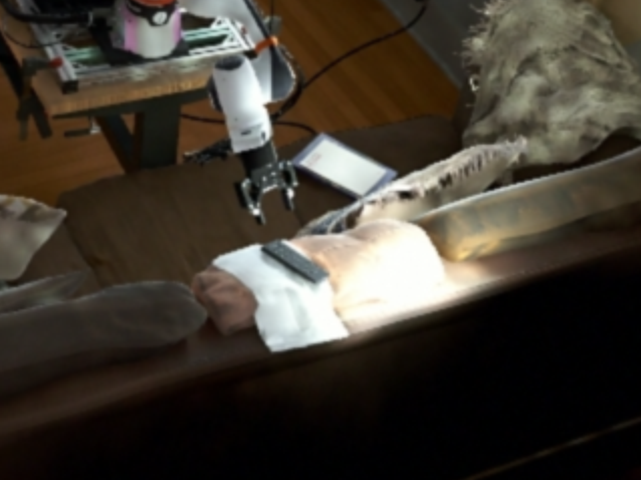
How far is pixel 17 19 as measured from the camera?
16.634 feet

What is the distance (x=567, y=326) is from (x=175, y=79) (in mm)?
1119

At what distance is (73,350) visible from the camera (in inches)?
160.21

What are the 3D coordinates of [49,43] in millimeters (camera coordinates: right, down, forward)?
(-660, -479, 5022)

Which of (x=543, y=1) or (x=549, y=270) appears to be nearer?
(x=549, y=270)

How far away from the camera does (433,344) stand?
4.548 m

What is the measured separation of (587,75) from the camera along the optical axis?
5.064 m

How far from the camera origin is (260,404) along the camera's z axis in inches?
173.29

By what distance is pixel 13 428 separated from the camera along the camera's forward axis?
4043 millimetres

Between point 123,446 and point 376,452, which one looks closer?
point 123,446

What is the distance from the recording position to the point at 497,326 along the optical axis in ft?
15.138

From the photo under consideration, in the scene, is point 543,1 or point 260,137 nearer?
point 260,137

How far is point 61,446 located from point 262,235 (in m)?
0.997

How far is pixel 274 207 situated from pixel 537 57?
2.438 feet

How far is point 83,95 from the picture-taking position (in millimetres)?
4922

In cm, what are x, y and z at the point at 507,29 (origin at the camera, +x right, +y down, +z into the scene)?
(46.6, -52.6, 518.7)

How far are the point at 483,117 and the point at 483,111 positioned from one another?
0.77 inches

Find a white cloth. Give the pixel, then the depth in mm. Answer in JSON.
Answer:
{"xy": [290, 308], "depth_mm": 4270}

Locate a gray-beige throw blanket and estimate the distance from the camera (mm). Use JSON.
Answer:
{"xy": [587, 83], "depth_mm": 5057}
